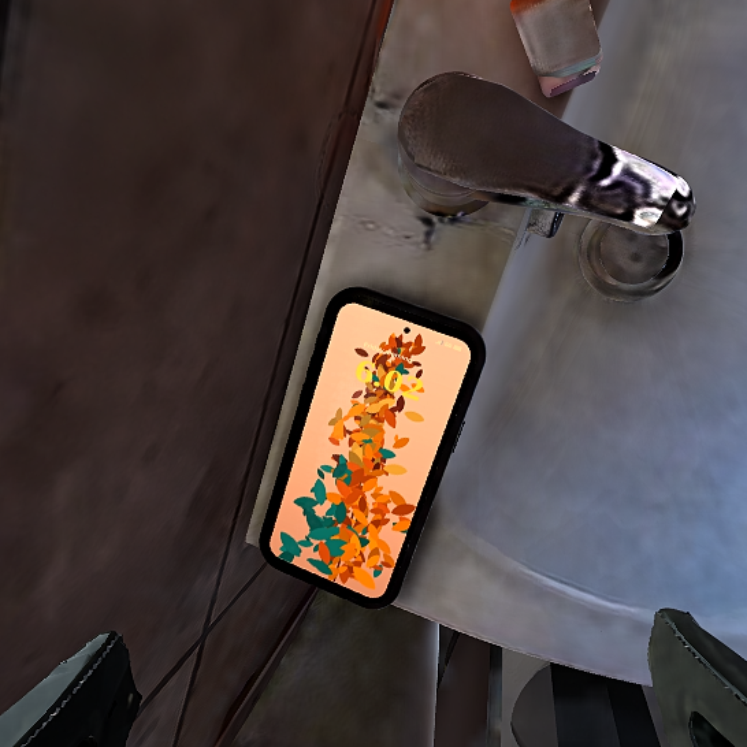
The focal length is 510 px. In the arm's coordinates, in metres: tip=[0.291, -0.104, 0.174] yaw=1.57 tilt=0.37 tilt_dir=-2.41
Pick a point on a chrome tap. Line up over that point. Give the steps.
Chrome tap: at (450, 126)
Where the gripper would land: (476, 386)
Error right in the picture ≈ 0.002 m
Error up in the picture ≈ 0.113 m
Picture right, in the arm's axes = (cos(yaw), sin(yaw)) = (cos(1.57), sin(1.57)) = (0.001, 1.000)
Picture up, in the arm's axes = (-sin(yaw), cos(yaw)) = (-1.000, 0.001)
Move = error right × picture right + error up × picture up = 0.002 × (0.001, 1.000) + 0.113 × (-1.000, 0.001) = (-0.113, 0.002) m
Goal = tip + move = (0.291, -0.104) + (-0.113, 0.002) = (0.178, -0.102) m
Distance to move = √((-0.113)² + 0.002²) = 0.113 m
Lined up before moving (within 0.02 m)? 0.113 ≥ 0.02, so no
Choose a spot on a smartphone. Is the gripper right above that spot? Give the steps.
Smartphone: at (382, 491)
Where the gripper would land: (476, 386)
Error right in the picture ≈ -0.045 m
Error up in the picture ≈ -0.044 m
Picture right, in the arm's axes = (cos(yaw), sin(yaw)) = (cos(1.57), sin(1.57)) = (0.001, 1.000)
Picture up, in the arm's axes = (-sin(yaw), cos(yaw)) = (-1.000, 0.001)
Move = error right × picture right + error up × picture up = -0.045 × (0.001, 1.000) + (-0.044) × (-1.000, 0.001) = (0.044, -0.045) m
Goal = tip + move = (0.291, -0.104) + (0.044, -0.045) = (0.335, -0.149) m
Distance to move = √(0.044² + (-0.045)²) = 0.063 m
Lined up (within 0.02 m)? 0.063 ≥ 0.02, so no
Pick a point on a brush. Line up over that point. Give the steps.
Brush: at (576, 55)
Where the gripper would land: (476, 386)
Error right in the picture ≈ 0.045 m
Error up in the picture ≈ 0.148 m
Picture right, in the arm's axes = (cos(yaw), sin(yaw)) = (cos(1.57), sin(1.57)) = (0.001, 1.000)
Picture up, in the arm's axes = (-sin(yaw), cos(yaw)) = (-1.000, 0.001)
Move = error right × picture right + error up × picture up = 0.045 × (0.001, 1.000) + 0.148 × (-1.000, 0.001) = (-0.148, 0.045) m
Goal = tip + move = (0.291, -0.104) + (-0.148, 0.045) = (0.143, -0.059) m
Distance to move = √((-0.148)² + 0.045²) = 0.155 m
Lined up before moving (within 0.02 m)? 0.155 ≥ 0.02, so no
